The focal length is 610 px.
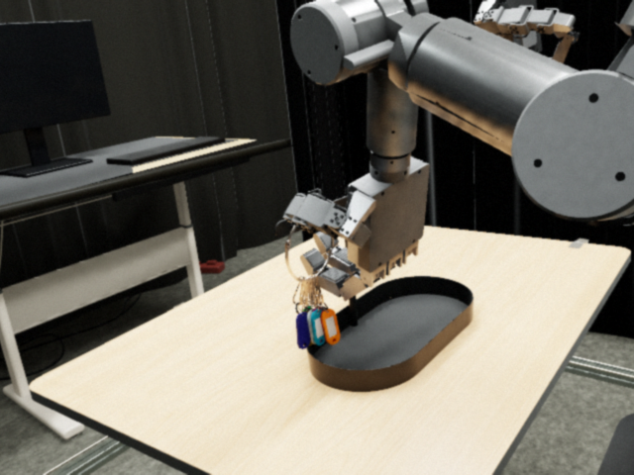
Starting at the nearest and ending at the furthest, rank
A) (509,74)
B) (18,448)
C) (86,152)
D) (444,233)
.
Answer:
1. (509,74)
2. (444,233)
3. (18,448)
4. (86,152)

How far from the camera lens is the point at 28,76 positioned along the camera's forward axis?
201.4cm

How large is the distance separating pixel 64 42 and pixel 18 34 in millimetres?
155

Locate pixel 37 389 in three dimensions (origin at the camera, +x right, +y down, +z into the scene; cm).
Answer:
(-36.6, 19.9, 81.5)

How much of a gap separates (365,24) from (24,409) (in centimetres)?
198.5

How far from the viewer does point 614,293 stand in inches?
77.05

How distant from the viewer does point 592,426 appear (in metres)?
1.636

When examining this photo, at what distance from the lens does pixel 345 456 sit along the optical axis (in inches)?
24.30

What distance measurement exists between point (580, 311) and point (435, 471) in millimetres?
402

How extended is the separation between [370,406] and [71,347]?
2.033m

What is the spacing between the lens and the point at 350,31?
0.475m

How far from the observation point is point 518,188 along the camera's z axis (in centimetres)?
202.9

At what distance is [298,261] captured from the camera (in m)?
1.177

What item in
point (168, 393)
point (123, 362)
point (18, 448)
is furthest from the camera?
point (18, 448)

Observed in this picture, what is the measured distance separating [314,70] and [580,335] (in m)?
0.531

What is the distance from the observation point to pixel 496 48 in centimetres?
43.0

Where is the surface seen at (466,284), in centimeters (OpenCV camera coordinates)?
(24.4, 7.7, 99.3)

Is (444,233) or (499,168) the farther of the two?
(499,168)

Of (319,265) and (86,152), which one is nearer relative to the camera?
(319,265)

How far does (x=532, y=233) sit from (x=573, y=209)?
183.2 centimetres

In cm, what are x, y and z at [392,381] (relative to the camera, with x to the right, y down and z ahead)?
(9.0, 17.1, 72.4)

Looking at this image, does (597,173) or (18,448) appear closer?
(597,173)

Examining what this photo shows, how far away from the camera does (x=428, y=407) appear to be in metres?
0.682
